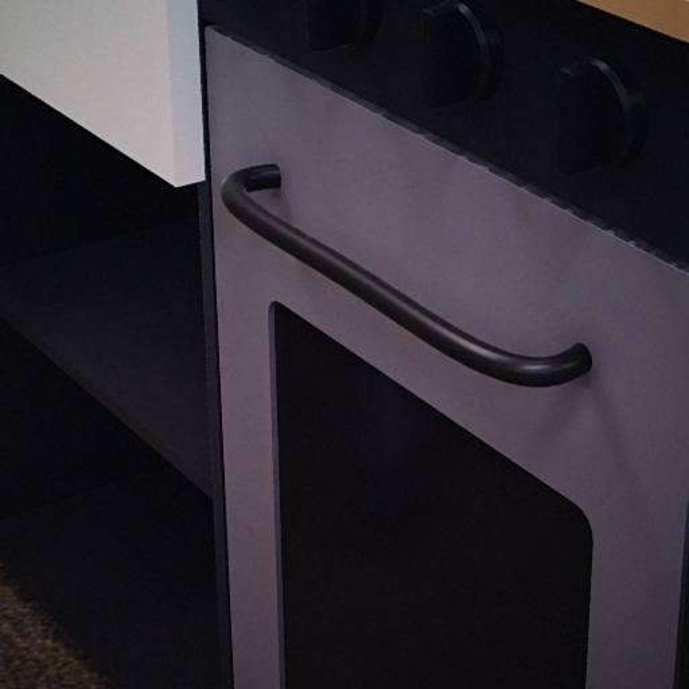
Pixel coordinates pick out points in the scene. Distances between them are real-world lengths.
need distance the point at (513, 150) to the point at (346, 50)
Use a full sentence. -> A straight line from the point at (513, 150) to the point at (346, 50) would be 97 millimeters long.
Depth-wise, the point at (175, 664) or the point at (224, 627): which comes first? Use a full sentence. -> Between the point at (175, 664) and the point at (224, 627), the lens is nearest to the point at (224, 627).
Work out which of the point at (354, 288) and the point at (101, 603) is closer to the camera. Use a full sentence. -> Checking the point at (354, 288) against the point at (101, 603), the one with less depth is the point at (354, 288).
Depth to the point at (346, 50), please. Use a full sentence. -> From the viewpoint of this photo, the point at (346, 50) is 713 millimeters away.
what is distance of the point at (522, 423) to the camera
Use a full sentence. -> From the lens, the point at (522, 423) is about 679 millimeters away.
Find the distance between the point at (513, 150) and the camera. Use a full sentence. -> The camera depth at the point at (513, 150) is 643 millimeters.
